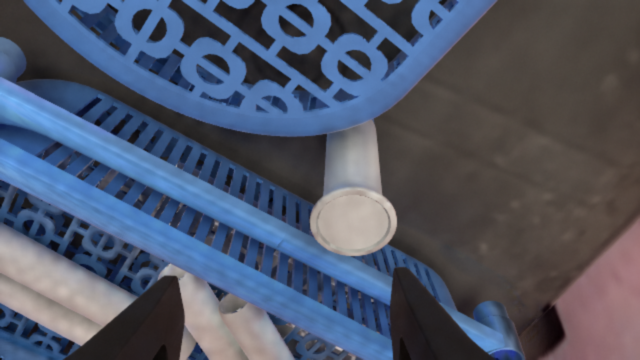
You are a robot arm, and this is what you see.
the blue plastic basket at (55, 111) distance along gripper axis - 101 mm
the blue plastic tray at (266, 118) distance along gripper axis - 94 mm
pixel (514, 331) distance along gripper axis - 106 mm
pixel (3, 217) distance along gripper axis - 130 mm
